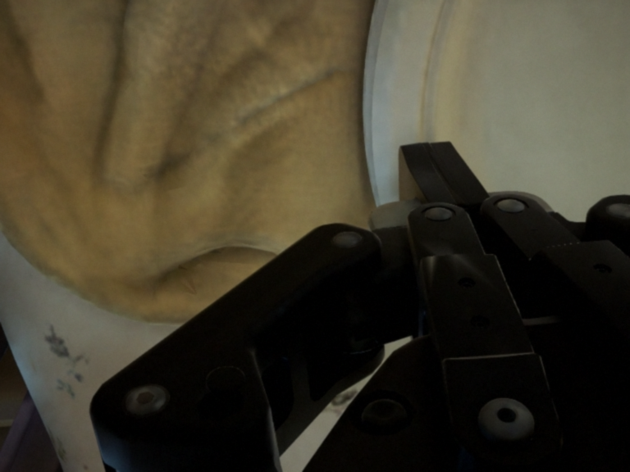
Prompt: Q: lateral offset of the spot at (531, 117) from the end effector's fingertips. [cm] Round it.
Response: 5 cm to the right

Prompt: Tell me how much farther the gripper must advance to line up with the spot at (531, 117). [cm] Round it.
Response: roughly 5 cm

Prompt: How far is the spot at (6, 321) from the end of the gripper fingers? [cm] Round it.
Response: roughly 23 cm

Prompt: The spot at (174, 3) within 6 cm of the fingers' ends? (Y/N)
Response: N

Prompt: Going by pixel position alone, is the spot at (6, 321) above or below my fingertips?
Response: below

